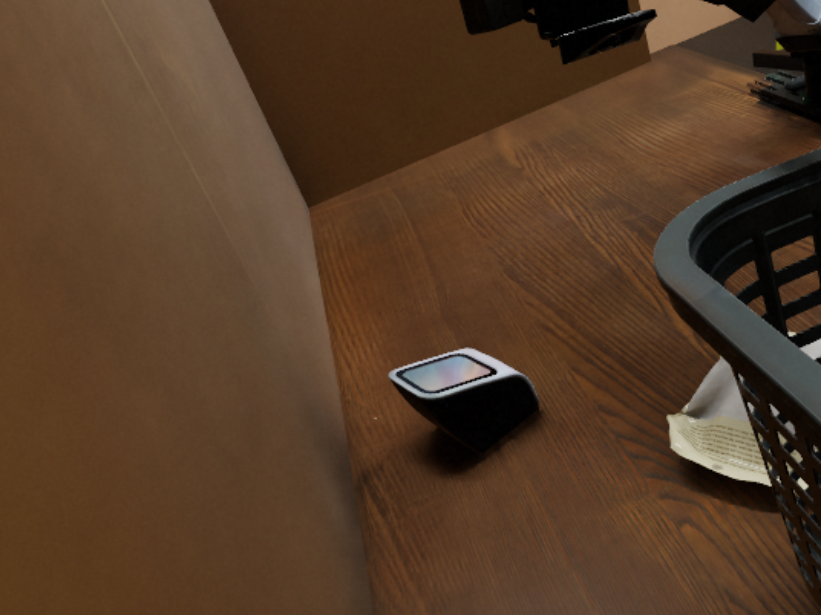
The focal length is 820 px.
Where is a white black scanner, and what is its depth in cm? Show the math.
Location: (451, 393)
Edge pixels: (420, 361), (517, 425)
Apparent size = √((517 − 420)² + (425 − 361)²) = 116 px
Actual size ≈ 11.6 cm
Depth = focal length × actual size ÷ apparent size = 820 × 11.6 ÷ 116 = 82.0 cm
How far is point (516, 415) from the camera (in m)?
0.801
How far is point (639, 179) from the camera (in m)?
1.191
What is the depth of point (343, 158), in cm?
154.5
